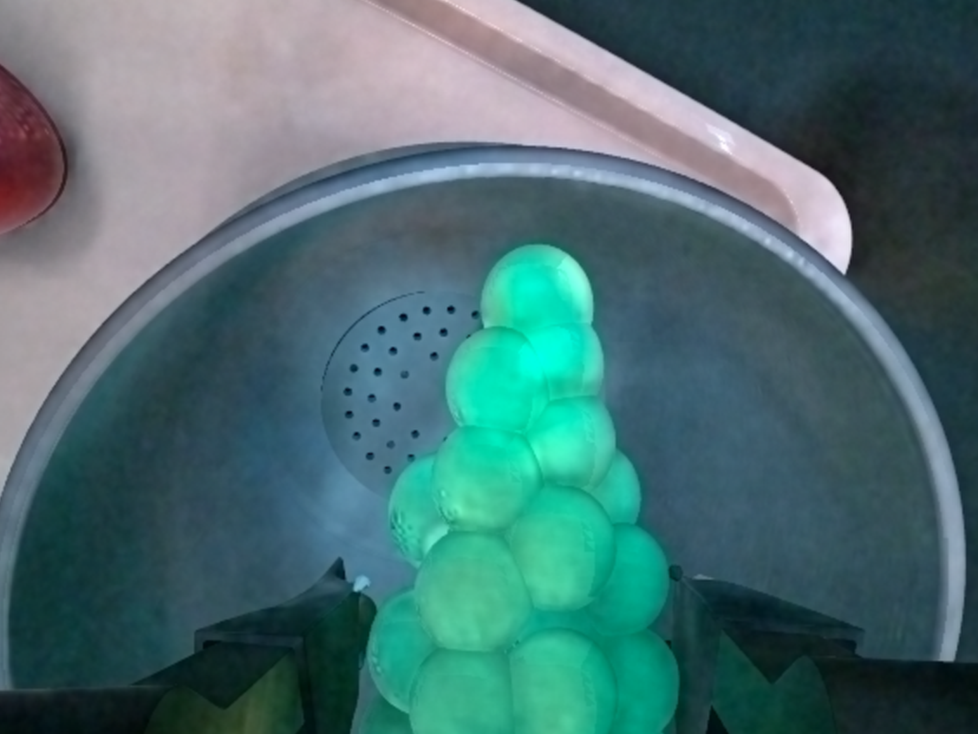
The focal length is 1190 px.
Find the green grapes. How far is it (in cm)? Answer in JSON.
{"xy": [498, 623], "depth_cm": 13.5}
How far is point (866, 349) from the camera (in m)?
0.148
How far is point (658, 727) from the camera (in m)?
0.146
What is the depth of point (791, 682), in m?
0.093
